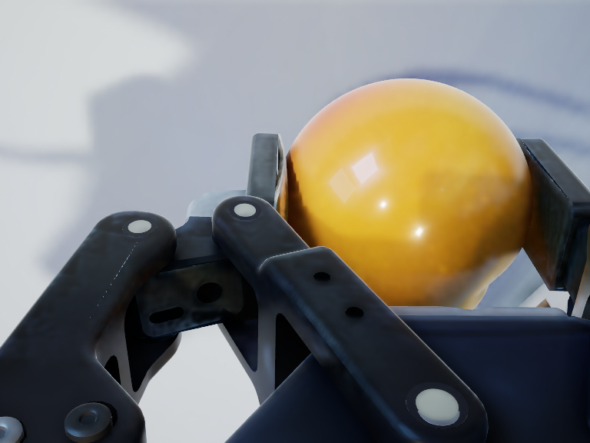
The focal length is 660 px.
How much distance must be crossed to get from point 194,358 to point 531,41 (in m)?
0.211

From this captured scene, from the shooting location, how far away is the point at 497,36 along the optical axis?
250mm

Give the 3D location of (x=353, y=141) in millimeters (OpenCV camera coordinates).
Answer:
(12, -17, 136)

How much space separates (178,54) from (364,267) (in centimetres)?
14.7

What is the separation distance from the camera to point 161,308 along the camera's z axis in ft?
0.384

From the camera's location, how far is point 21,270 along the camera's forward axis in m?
0.295

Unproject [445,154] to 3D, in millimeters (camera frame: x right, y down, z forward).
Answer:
(30, -13, 131)

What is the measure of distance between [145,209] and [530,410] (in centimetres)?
22.2

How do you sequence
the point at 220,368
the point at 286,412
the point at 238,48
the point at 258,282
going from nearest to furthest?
the point at 286,412 < the point at 258,282 < the point at 238,48 < the point at 220,368

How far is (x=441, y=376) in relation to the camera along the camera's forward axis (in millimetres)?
78

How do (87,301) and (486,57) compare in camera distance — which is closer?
(87,301)

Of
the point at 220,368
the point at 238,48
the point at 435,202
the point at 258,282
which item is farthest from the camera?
the point at 220,368

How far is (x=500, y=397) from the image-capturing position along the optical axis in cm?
8.5

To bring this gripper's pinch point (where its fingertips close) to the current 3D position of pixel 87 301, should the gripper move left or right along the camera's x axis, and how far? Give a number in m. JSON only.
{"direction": "left", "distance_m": 0.055}

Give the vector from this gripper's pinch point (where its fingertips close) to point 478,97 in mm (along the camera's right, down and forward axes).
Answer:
(48, -34, 92)

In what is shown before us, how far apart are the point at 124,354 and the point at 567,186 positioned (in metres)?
0.096

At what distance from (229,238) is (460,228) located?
48mm

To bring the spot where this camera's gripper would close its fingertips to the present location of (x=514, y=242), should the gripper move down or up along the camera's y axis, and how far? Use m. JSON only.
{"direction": "down", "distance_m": 0.020}

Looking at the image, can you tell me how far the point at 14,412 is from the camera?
0.251ft

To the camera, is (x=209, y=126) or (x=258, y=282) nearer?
(x=258, y=282)

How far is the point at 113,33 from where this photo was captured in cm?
24.3

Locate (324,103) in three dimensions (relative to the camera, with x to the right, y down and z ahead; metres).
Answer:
(0.012, -0.047, 0.261)

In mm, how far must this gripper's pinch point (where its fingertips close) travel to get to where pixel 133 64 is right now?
125

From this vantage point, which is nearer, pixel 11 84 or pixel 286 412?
pixel 286 412

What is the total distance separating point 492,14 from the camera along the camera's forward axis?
0.806 ft

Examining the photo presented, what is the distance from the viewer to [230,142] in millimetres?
268

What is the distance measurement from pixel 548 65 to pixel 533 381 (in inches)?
7.88
